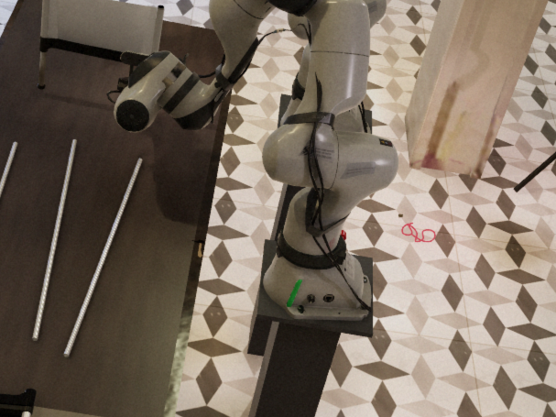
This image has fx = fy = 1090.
**How far is the spot at pixel (120, 214) from where the picture was taken (metres)?**
2.30 metres

**please estimate depth for the spot at pixel (93, 253)
(Unit: metres)**
2.21 metres

**From the camera's point of view, is the long straight rod at (132, 180) or the spot at pixel (310, 78) farther away?**
The long straight rod at (132, 180)

**Which is farther out, the spot at pixel (212, 146) or the spot at pixel (82, 267)?**
The spot at pixel (212, 146)

**From the camera, how far is the spot at pixel (80, 307) (metres)?**
2.09 metres

**Could you estimate how far the spot at pixel (312, 45) is from the camera (metres)?**
1.99 metres

**Checking: how far is the spot at pixel (120, 214) from the long straight rod at (132, 180) (metres)?**
0.12 metres

